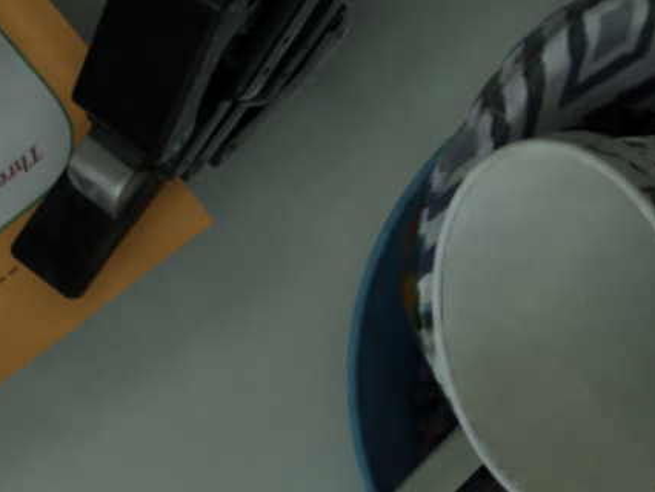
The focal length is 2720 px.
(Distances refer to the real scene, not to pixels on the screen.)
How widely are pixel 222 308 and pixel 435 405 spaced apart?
0.253 feet

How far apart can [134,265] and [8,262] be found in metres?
0.032

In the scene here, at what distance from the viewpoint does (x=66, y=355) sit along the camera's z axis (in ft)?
2.470

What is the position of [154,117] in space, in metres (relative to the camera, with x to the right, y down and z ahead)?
(-0.040, -0.030, 0.628)

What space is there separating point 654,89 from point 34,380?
0.190 metres

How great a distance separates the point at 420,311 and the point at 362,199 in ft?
0.373

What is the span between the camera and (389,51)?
77.1cm

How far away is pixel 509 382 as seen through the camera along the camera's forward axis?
25.37 inches

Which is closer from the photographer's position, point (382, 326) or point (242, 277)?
point (382, 326)

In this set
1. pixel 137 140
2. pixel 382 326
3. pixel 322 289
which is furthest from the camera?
pixel 322 289

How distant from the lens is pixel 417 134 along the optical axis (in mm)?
764

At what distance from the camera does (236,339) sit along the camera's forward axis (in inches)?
29.59

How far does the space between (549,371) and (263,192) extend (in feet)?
0.459

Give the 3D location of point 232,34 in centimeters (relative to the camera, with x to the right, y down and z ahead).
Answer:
(-2.1, -4.8, 61.9)

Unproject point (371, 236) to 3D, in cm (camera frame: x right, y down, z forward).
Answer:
(1.2, -0.3, 75.7)

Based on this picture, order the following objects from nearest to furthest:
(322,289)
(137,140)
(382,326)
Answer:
(137,140), (382,326), (322,289)

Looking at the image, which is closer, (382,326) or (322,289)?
(382,326)

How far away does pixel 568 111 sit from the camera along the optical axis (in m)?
0.679

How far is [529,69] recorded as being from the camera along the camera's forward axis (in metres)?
0.665

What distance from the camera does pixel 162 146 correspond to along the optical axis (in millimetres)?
632

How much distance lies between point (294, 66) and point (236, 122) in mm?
20

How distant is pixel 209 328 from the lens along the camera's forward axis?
0.753 m
